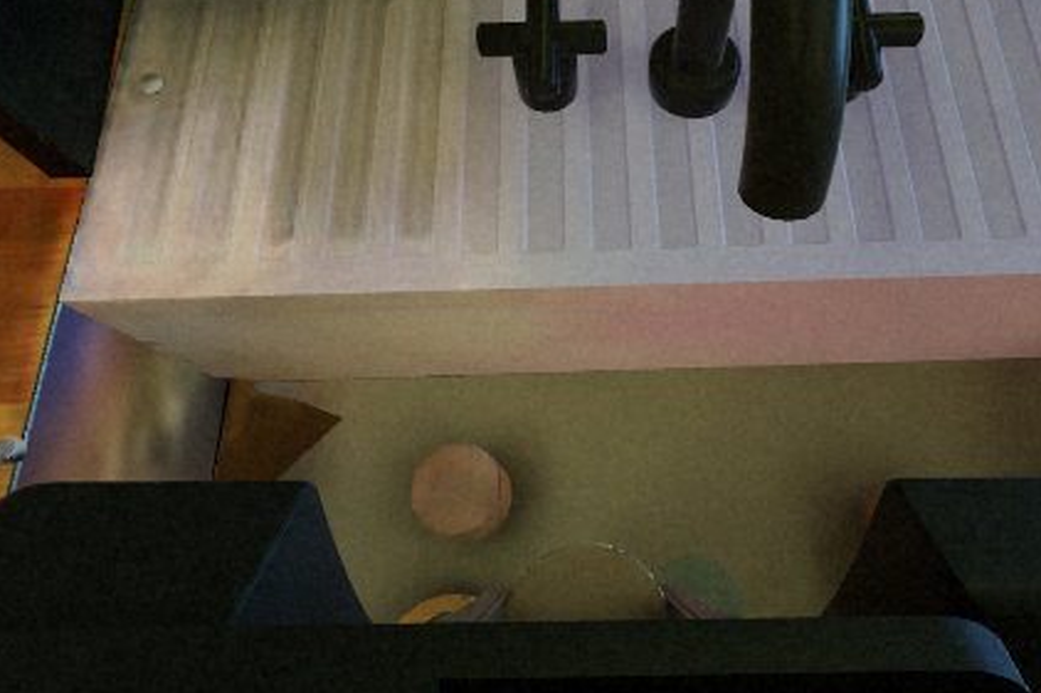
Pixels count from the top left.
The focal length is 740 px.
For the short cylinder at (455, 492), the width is 0.031 m.
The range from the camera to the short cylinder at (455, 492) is 0.234 m.
